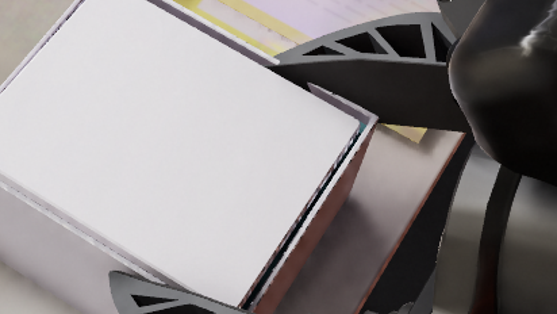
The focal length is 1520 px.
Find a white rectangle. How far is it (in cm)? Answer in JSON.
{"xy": [120, 95], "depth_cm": 44.3}
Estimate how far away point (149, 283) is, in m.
0.403
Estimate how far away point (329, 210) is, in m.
0.451
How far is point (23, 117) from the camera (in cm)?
43.4
